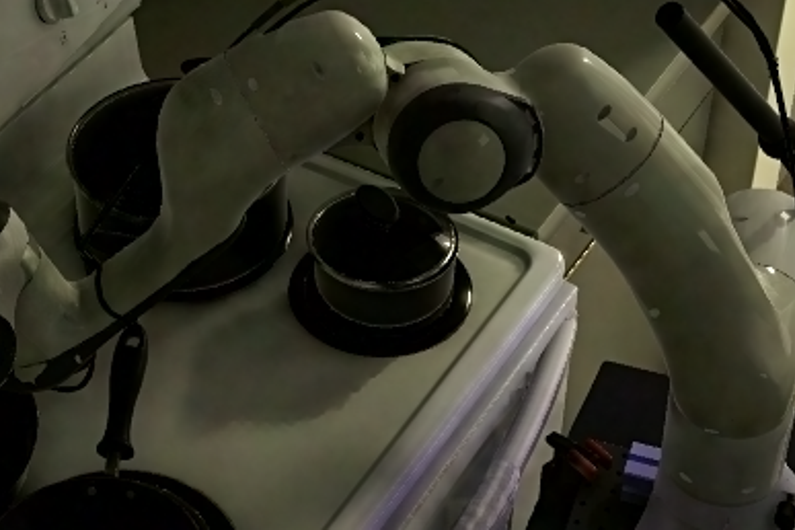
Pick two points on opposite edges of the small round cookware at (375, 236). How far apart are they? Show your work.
True size ≈ 14.9 cm
Endpoints: (306, 230), (453, 244)
Apparent size = sqrt((453 - 306)^2 + (244 - 230)^2) = 148 px
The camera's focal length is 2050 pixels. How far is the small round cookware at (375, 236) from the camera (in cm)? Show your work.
Distance from the camera = focal length * true size / apparent size = 2050 * 14.9 / 148 = 206.4 cm
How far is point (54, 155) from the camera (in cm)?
226.5
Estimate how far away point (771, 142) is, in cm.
221.1
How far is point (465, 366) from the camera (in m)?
2.032
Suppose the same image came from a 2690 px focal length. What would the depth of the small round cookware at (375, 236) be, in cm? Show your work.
Distance from the camera = focal length * true size / apparent size = 2690 * 14.9 / 148 = 270.8 cm
